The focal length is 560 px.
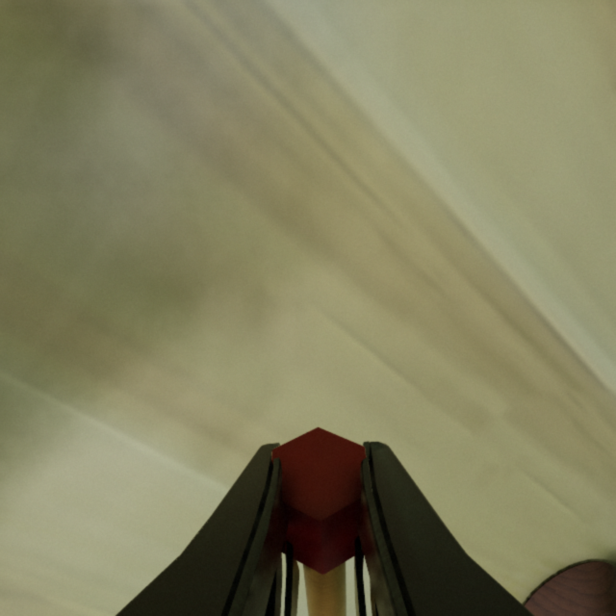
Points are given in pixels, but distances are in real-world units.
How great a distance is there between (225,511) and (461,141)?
0.529 feet

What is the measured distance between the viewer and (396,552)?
62 millimetres

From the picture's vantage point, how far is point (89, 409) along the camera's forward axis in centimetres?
19.9

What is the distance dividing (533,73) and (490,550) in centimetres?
24.1

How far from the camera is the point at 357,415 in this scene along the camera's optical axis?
0.235 m

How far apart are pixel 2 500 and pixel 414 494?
0.611 ft

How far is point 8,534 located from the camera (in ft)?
0.696

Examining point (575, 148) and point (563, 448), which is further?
point (563, 448)

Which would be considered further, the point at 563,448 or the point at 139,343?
the point at 563,448

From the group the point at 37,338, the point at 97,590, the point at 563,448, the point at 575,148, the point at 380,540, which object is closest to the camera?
the point at 380,540

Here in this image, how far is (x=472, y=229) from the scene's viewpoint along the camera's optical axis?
0.693 ft

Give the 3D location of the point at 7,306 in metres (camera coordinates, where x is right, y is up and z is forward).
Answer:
(-0.094, 0.000, 0.175)

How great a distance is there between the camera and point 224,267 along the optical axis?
190mm

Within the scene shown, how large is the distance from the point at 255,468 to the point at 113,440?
0.139 m

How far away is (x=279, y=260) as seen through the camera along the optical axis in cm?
19.4

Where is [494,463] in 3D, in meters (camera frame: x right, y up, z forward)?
(0.091, -0.076, 0.274)

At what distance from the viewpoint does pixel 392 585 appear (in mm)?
56

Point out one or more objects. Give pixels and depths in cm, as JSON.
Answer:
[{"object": "pin", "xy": [319, 527], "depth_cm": 8.1}]
